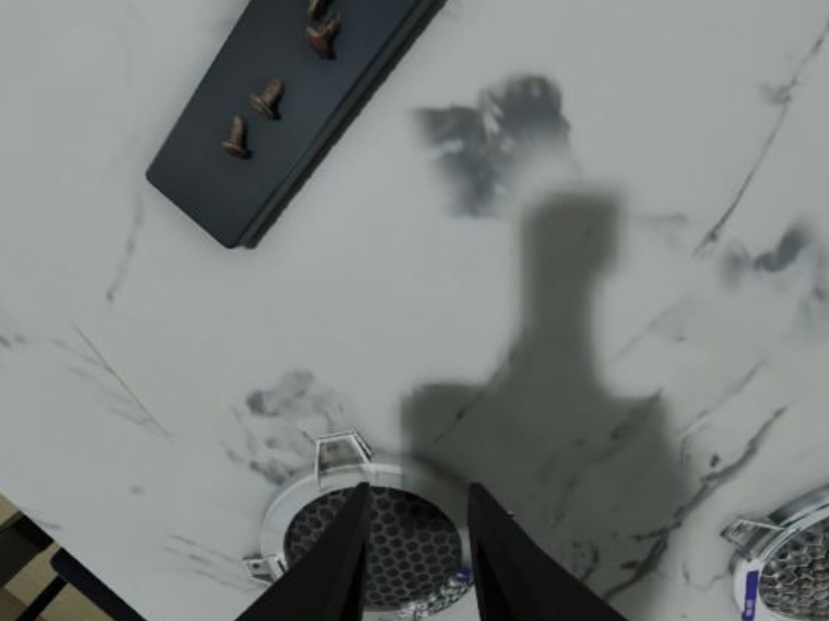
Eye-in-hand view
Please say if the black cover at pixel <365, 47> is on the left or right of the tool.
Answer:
left
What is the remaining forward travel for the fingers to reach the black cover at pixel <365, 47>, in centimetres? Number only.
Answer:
4.3
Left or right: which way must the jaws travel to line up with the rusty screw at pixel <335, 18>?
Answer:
left
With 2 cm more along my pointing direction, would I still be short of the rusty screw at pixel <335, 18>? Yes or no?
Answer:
yes
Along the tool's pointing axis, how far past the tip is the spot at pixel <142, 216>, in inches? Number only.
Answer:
2.1
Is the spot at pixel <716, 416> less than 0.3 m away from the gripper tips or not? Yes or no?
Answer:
yes
